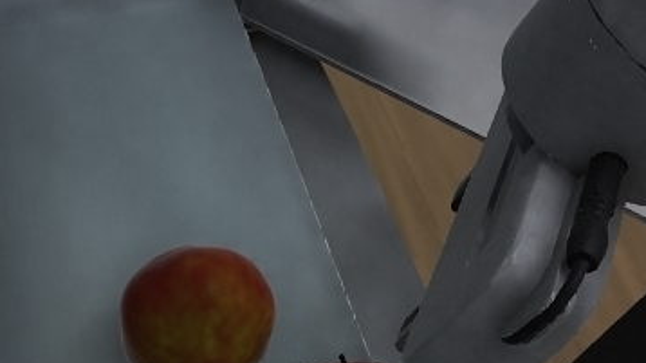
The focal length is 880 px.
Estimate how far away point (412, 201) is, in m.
1.82
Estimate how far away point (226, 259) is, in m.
0.40
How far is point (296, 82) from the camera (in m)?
0.61
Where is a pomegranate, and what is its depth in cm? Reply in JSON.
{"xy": [201, 293], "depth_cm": 38.4}
